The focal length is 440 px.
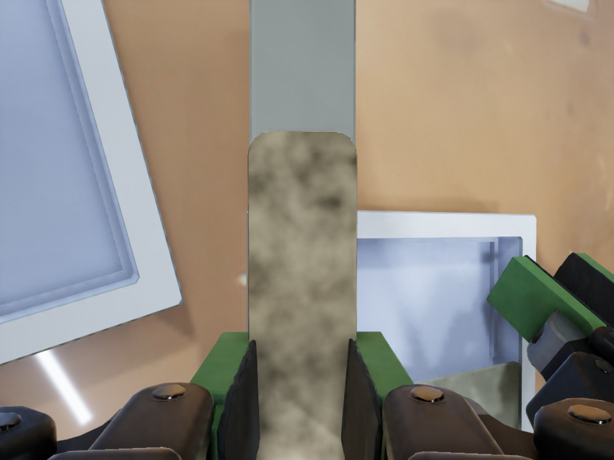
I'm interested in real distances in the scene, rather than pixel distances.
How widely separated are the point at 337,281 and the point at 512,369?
121mm

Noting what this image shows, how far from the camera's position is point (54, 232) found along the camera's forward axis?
0.11 metres

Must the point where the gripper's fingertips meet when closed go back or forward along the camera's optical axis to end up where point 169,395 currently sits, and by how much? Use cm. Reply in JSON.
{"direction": "back", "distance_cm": 4.5}

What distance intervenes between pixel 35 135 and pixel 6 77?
0.01 m

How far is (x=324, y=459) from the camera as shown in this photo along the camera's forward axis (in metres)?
0.10

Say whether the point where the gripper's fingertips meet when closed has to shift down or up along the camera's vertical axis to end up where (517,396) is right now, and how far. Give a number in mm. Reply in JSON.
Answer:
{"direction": "down", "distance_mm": 32}

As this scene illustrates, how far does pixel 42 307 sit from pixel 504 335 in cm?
16.9

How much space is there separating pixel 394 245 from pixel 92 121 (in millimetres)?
107

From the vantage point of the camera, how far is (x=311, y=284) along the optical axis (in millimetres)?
96

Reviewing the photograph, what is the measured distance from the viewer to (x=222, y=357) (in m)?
0.08

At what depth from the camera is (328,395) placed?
3.82 inches

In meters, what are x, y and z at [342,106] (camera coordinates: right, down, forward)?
(0.008, -0.027, 0.096)

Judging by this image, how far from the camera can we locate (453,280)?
0.591ft

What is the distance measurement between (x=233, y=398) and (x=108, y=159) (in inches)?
2.73

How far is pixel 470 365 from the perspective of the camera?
0.608 ft

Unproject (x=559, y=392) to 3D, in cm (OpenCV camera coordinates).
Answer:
(7.3, 4.7, 12.7)

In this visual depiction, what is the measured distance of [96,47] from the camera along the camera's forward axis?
10.5cm

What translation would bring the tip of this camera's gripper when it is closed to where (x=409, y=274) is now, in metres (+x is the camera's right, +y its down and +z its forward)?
(0.041, -0.018, 0.065)

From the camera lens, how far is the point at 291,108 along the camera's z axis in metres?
0.10

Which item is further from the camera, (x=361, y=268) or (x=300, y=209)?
(x=361, y=268)

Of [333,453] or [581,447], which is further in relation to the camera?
[333,453]

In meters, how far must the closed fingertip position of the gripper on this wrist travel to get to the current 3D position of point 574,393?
0.08

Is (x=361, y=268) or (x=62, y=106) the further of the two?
(x=361, y=268)

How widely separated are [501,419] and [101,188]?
16.8 centimetres

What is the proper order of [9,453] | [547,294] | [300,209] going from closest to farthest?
[9,453] → [300,209] → [547,294]

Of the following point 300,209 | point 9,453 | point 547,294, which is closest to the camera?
point 9,453

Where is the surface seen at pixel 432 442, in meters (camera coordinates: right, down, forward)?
(0.013, 0.023, 0.047)
